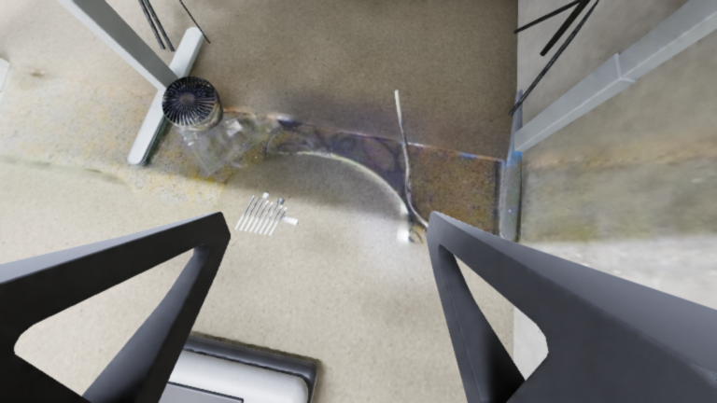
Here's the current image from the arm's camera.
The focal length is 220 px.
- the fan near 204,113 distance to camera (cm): 85.0
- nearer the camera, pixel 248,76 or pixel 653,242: pixel 653,242
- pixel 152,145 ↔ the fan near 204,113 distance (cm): 22.6
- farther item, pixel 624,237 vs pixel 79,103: pixel 79,103
